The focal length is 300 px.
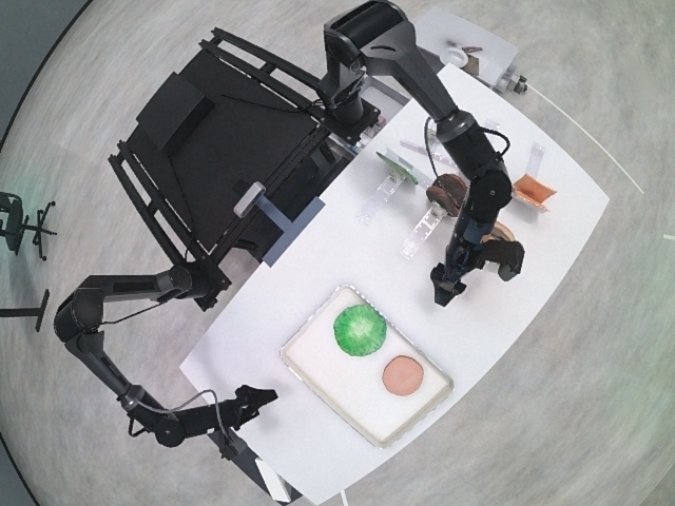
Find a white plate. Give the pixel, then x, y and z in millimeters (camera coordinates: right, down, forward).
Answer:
(450, 56), at (533, -924, 1127)

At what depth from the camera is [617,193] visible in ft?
3.821

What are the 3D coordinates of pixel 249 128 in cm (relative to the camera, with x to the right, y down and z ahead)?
(-26.5, -37.6, 82.2)

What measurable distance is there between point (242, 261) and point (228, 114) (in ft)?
2.951

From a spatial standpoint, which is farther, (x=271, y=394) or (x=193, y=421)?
(x=271, y=394)

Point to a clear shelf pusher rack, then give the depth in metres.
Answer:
[423,226], 0.663 metres

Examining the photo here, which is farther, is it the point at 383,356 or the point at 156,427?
the point at 383,356

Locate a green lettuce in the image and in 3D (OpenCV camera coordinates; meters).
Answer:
(367,329), at (0.067, 0.170, 0.650)

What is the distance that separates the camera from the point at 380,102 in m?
1.489

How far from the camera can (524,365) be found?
1.228 metres

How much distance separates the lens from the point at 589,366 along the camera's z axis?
44.71 inches

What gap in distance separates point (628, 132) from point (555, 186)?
1538mm

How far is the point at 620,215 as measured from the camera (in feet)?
3.785

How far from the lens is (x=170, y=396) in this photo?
5.332 ft

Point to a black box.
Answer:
(171, 124)

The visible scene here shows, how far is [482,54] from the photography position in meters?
1.100

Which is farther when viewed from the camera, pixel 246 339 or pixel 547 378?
pixel 547 378

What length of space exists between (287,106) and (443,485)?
1.925 meters

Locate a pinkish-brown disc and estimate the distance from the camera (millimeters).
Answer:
(399, 370), 632 millimeters

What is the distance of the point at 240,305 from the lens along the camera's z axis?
74.5 centimetres

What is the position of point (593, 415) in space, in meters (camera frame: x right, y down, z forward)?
(1.468, 0.935, 1.087)

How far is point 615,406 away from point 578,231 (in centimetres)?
149.2

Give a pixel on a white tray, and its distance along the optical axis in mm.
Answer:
(375, 417), 648 mm
